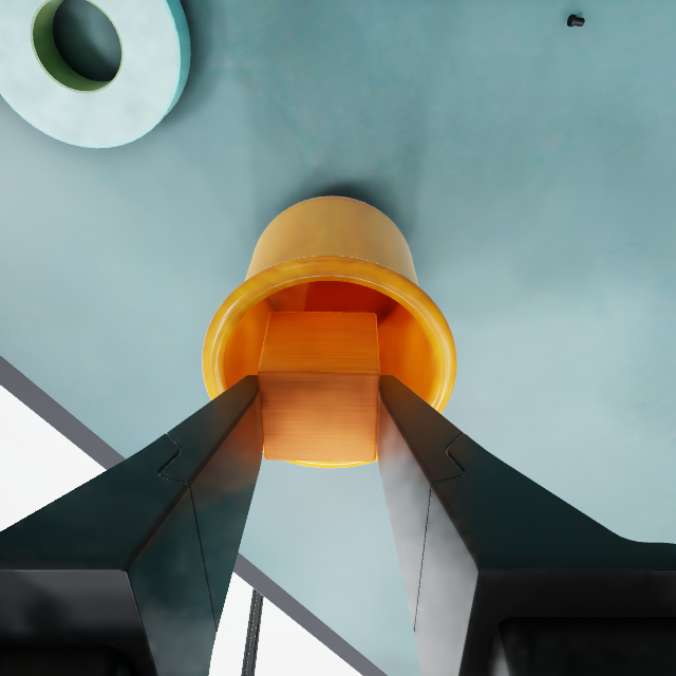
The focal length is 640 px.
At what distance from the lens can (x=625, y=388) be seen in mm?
231

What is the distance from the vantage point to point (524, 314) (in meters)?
0.215

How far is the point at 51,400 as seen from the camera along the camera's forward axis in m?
0.237

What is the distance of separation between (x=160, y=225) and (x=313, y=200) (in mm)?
51

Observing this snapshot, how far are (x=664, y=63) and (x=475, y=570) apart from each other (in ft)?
0.522

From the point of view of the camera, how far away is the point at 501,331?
219 mm

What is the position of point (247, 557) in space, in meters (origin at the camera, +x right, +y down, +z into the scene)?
(-0.040, 0.096, 0.281)

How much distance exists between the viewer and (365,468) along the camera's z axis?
0.253m

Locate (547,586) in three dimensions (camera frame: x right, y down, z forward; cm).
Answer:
(2.4, 2.9, 7.4)

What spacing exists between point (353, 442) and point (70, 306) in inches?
4.83

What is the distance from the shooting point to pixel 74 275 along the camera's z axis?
209mm

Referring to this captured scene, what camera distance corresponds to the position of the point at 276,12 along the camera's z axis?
16.7cm

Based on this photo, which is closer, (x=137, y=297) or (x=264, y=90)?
(x=264, y=90)

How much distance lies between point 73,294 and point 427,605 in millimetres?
161

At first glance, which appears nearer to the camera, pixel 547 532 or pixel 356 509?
pixel 547 532

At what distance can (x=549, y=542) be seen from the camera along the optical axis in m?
0.077

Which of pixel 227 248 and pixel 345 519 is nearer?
pixel 227 248
